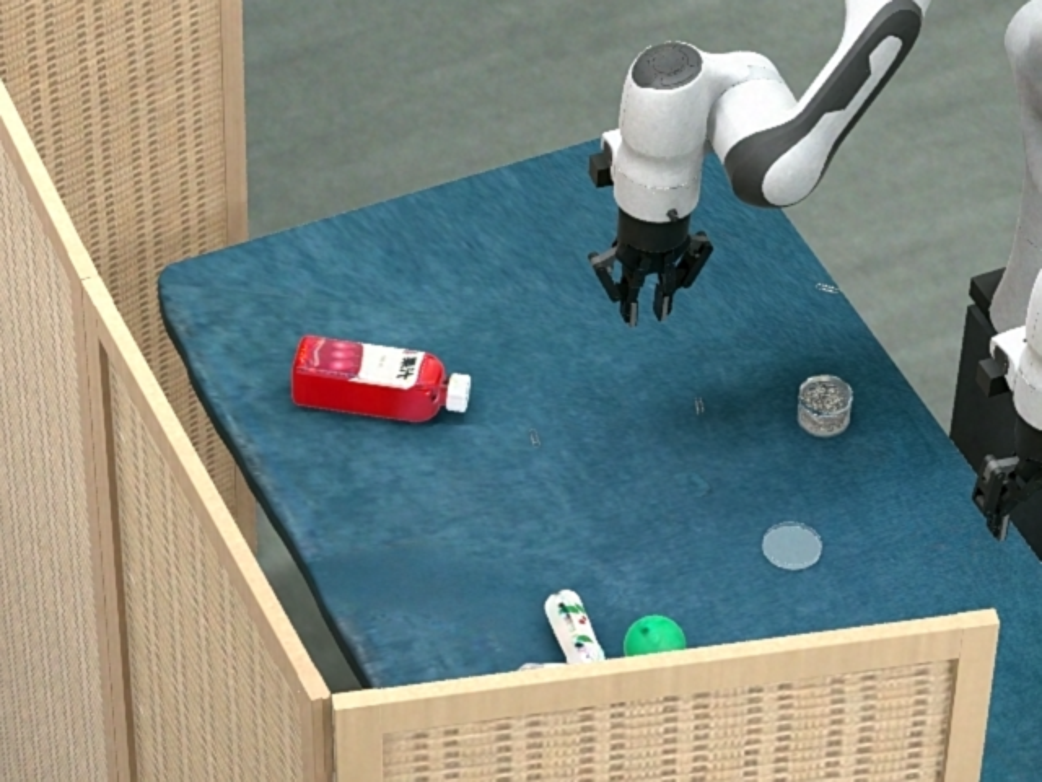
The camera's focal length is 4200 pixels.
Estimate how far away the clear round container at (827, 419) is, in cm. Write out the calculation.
Real size ≈ 7.0 cm
Edge pixels: (821, 436), (828, 374)
Size in pixels = √((828 - 821)² + (436 - 374)²) = 62 px
Distance from the camera = focal length × real size / size in pixels = 4200 × 7.0 / 62 = 474.2 cm
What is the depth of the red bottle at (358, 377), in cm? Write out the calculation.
Real size ≈ 16.8 cm
Edge pixels: (293, 368), (447, 390)
Size in pixels = √((447 - 293)² + (390 - 368)²) = 156 px
Distance from the camera = focal length × real size / size in pixels = 4200 × 16.8 / 156 = 452.3 cm
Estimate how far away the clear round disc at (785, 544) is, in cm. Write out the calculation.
Real size ≈ 6.1 cm
Edge pixels: (763, 540), (820, 551)
Size in pixels = √((820 - 763)² + (551 - 540)²) = 58 px
Distance from the camera = focal length × real size / size in pixels = 4200 × 6.1 / 58 = 441.7 cm
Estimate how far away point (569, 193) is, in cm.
481.9
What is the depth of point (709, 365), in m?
4.628
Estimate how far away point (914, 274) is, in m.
5.811
